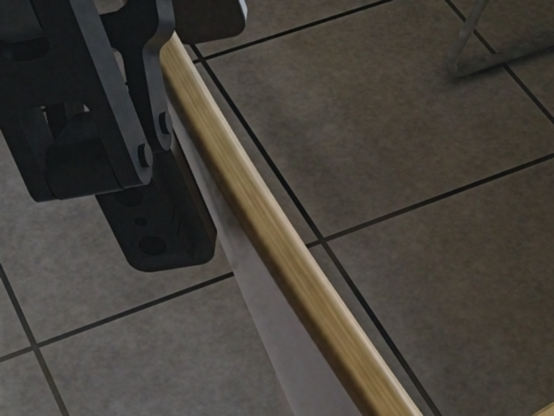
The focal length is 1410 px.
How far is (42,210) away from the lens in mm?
1429

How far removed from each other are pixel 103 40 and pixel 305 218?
1.143m

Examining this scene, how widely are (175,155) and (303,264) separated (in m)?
0.055

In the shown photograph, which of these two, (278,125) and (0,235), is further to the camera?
(278,125)

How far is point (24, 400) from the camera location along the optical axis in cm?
127.3

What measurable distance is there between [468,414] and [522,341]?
99 mm

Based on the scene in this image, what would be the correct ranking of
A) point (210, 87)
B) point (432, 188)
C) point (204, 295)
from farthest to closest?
1. point (210, 87)
2. point (432, 188)
3. point (204, 295)

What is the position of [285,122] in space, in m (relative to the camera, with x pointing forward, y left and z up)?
(1.513, -0.009, 0.092)

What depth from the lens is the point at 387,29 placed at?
5.297ft

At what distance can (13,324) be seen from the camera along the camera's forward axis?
4.367ft

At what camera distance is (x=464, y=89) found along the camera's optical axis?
154.6 centimetres

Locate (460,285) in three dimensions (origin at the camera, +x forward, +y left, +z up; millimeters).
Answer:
(1359, -177, -75)

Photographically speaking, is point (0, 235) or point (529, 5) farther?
point (529, 5)

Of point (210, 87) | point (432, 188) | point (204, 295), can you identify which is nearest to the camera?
point (204, 295)

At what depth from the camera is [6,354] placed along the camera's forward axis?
1.308 meters

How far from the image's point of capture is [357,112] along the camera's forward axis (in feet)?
4.994

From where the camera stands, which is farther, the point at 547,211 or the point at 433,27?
the point at 433,27

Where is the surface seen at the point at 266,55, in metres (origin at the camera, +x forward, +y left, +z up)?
(1.586, 0.012, 0.172)

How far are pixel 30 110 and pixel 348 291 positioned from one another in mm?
1077

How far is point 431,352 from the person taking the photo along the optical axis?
1.305 m

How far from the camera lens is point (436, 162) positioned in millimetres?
1470

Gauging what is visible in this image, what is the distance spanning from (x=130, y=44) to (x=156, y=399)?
99.4 centimetres

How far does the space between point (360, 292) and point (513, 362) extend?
0.161 meters
